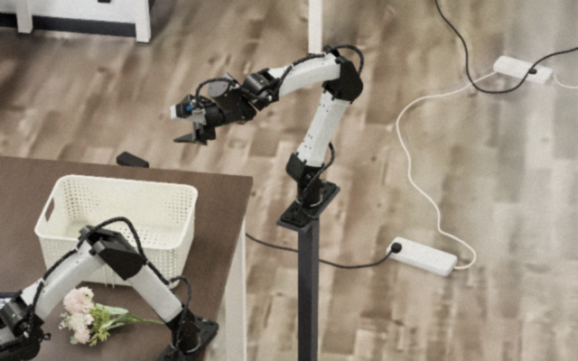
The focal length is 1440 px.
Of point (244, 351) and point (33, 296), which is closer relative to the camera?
point (33, 296)

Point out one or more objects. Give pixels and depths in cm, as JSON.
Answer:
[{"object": "power strip", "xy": [412, 257], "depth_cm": 478.7}]

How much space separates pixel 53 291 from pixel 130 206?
0.717 metres

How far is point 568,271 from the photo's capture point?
4.776 m

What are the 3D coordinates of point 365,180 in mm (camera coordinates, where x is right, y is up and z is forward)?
(274, 2, 5186)

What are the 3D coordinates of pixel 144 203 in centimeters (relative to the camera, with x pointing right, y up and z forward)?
(-37.1, -5.9, 369.4)

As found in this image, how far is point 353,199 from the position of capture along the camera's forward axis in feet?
16.721

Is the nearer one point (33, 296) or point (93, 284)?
point (33, 296)

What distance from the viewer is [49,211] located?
3.802 meters

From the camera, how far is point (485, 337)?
451.7 cm

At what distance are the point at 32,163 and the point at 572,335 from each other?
176.7 cm

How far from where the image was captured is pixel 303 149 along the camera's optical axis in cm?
368.6

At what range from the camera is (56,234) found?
11.980ft

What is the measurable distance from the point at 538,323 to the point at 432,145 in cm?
101.2

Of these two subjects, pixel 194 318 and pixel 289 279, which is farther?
pixel 289 279

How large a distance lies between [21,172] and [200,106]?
74.6cm

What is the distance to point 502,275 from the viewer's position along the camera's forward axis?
15.613 ft

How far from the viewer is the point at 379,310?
462.1 cm
